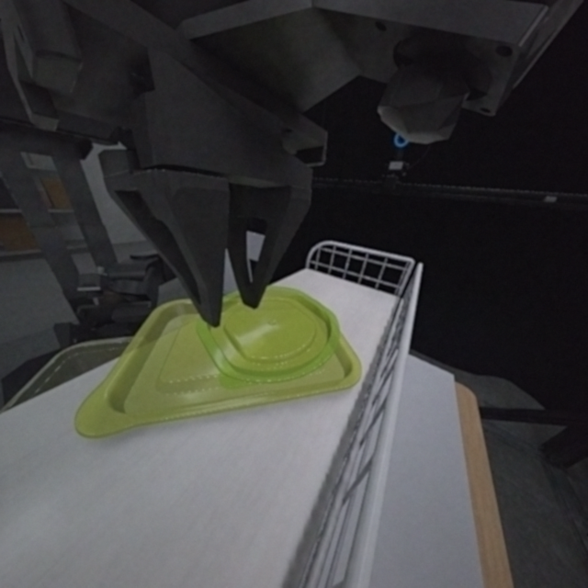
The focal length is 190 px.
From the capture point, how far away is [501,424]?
3.204ft

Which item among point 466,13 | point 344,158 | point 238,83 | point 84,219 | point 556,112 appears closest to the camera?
point 466,13

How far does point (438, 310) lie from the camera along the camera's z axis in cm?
96.4

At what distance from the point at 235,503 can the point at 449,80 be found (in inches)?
5.38

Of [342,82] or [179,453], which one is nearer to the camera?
[342,82]

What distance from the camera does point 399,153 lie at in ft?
2.501

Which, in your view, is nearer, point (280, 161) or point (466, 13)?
point (466, 13)

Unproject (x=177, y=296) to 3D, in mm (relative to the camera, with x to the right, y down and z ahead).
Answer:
(-1093, 22, 1746)

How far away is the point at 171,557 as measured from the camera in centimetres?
6.1

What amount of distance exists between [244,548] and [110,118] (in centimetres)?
17.0

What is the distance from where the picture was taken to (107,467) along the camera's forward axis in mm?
78

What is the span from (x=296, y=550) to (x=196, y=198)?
0.402 ft

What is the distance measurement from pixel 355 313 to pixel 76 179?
0.779m

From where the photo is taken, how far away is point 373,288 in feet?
3.607

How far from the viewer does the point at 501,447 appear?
87.5cm

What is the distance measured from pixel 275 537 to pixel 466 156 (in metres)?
1.143

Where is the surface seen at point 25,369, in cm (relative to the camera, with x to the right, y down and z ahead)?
(-103.5, 29.2, 71.5)

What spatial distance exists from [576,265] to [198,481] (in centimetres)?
122.8

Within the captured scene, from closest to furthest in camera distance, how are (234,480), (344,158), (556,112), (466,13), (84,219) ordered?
(466,13) < (234,480) < (84,219) < (556,112) < (344,158)

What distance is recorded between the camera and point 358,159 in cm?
94.0

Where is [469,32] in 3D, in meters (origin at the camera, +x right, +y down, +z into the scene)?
(0.026, -0.038, 0.027)

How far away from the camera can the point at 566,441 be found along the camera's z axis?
782 mm

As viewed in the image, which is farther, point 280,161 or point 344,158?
point 344,158
